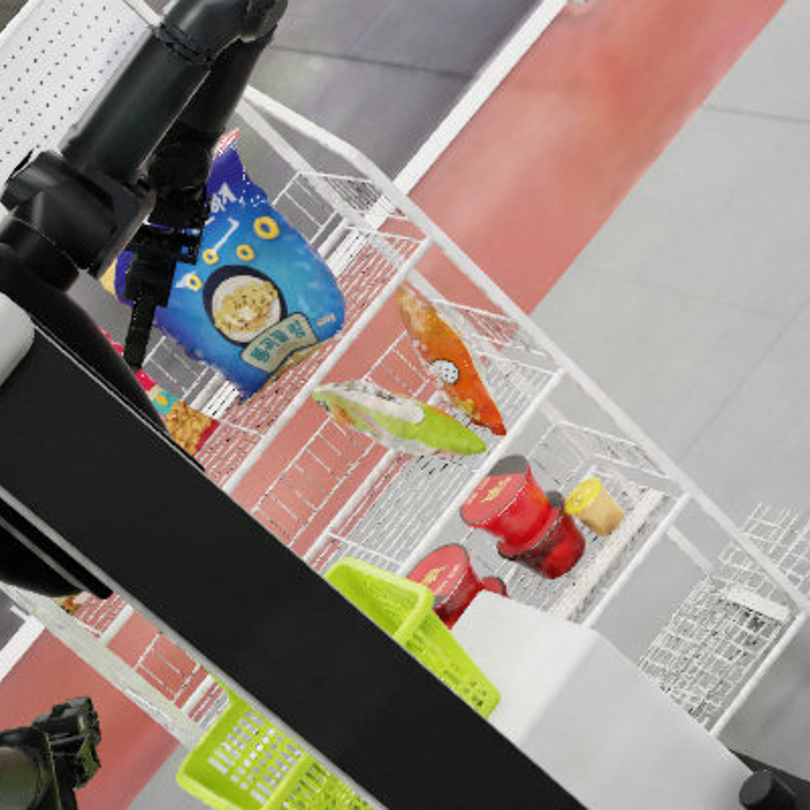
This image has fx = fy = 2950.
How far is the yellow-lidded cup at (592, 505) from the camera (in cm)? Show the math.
Physical span ≈ 7.9 cm
Opposite edges: (575, 488), (615, 528)
Span in the image = sqrt((615 - 575)^2 + (528 - 488)^2) = 57 px
Distance from the camera = focal length * physical span / span in the image = 2950 * 7.9 / 57 = 408.9 cm
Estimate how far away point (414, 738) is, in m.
3.206
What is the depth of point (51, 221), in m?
3.185
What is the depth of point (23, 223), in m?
3.165
